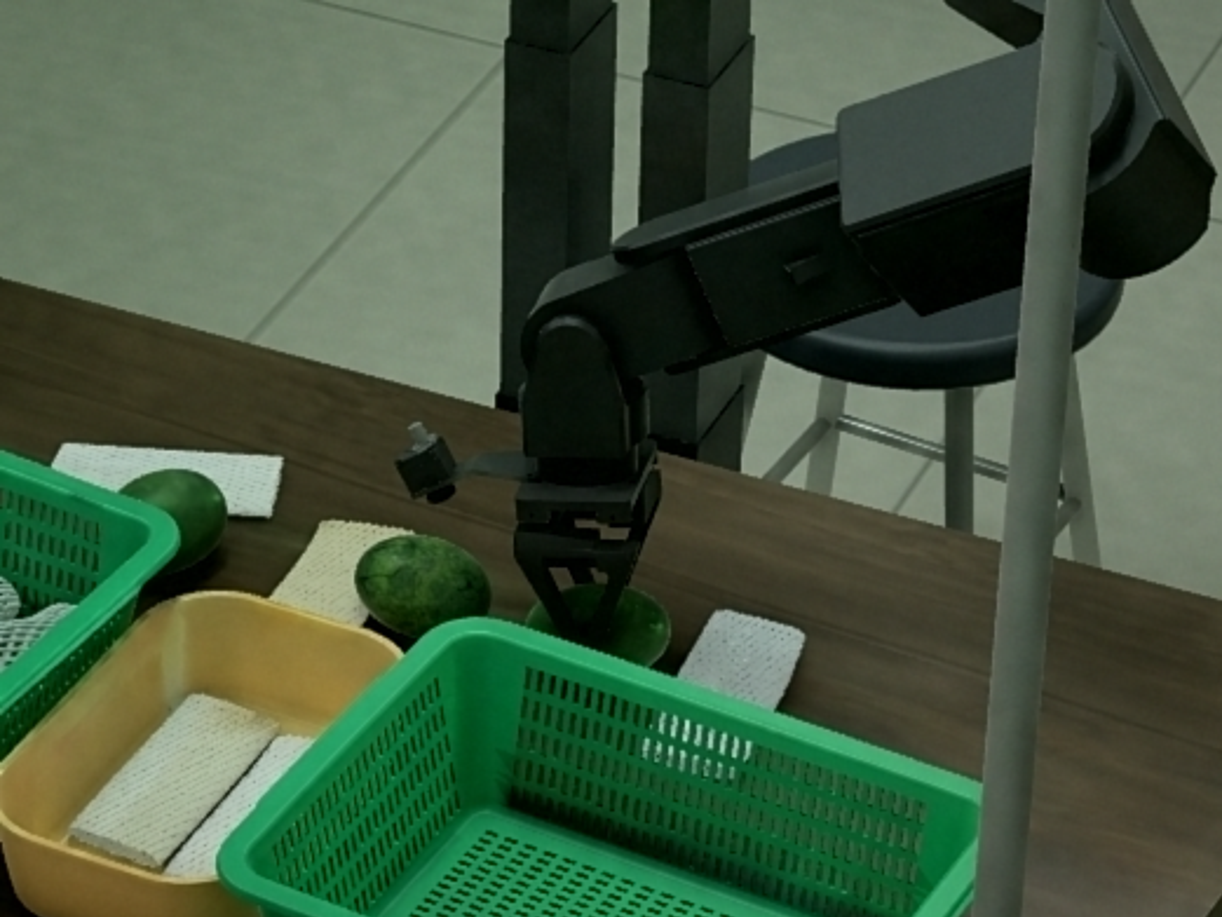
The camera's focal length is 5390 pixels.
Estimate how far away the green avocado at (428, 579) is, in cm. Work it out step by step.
True span: about 6.9 cm
Endpoints: (363, 602), (479, 562)
Span in the image = sqrt((479 - 363)^2 + (602 - 562)^2) = 123 px
Distance = focal length * true span / span in the image = 5390 * 6.9 / 123 = 302.4 cm
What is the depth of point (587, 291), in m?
2.92
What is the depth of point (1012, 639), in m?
2.27
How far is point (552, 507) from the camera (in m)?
2.94
